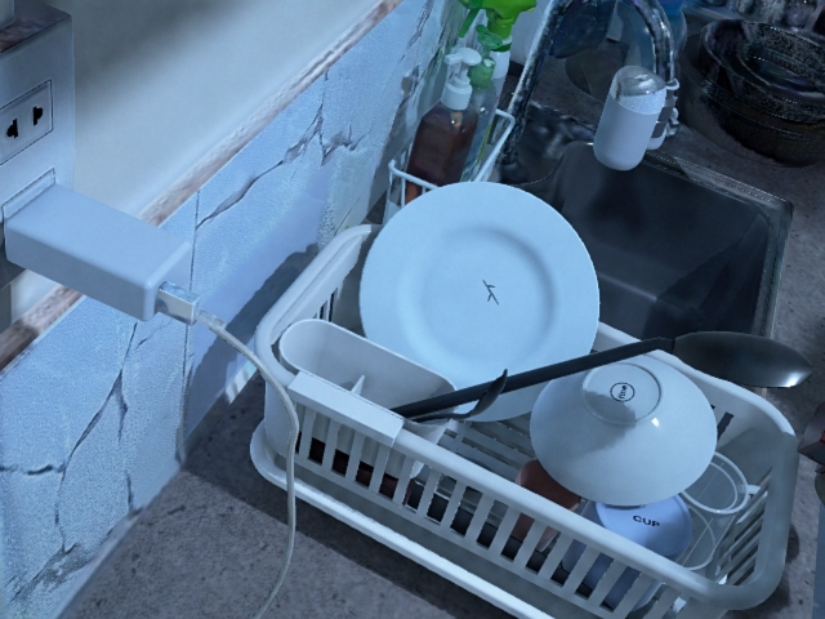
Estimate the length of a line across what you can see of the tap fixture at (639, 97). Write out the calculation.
Physical size ≈ 18.3 cm
Edges: (623, 170), (661, 7)
Apparent size = √((661 − 623)² + (170 − 7)²) = 167 px
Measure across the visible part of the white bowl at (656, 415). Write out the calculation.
Physical size ≈ 14.5 cm
Edges: (538, 459), (712, 410)
Apparent size = √((712 − 538)² + (459 − 410)²) = 181 px
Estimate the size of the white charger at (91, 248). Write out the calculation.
Physical size ≈ 9.2 cm
Edges: (13, 214), (201, 296)
Apparent size = √((201 − 13)² + (296 − 214)²) = 205 px
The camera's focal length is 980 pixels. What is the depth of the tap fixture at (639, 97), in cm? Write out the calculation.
Depth = focal length × physical size ÷ apparent size = 980 × 18.3 ÷ 167 = 107.4 cm
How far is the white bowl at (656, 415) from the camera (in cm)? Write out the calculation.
Depth = focal length × physical size ÷ apparent size = 980 × 14.5 ÷ 181 = 78.5 cm
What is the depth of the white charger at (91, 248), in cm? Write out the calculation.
Depth = focal length × physical size ÷ apparent size = 980 × 9.2 ÷ 205 = 44.0 cm
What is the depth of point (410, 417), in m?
0.78
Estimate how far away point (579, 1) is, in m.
1.38
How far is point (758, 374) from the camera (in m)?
0.63
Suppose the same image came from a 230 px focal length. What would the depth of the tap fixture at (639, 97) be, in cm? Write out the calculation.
Depth = focal length × physical size ÷ apparent size = 230 × 18.3 ÷ 167 = 25.2 cm
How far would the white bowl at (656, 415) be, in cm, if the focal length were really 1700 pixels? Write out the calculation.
Depth = focal length × physical size ÷ apparent size = 1700 × 14.5 ÷ 181 = 136.2 cm
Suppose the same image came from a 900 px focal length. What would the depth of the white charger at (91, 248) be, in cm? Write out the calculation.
Depth = focal length × physical size ÷ apparent size = 900 × 9.2 ÷ 205 = 40.4 cm
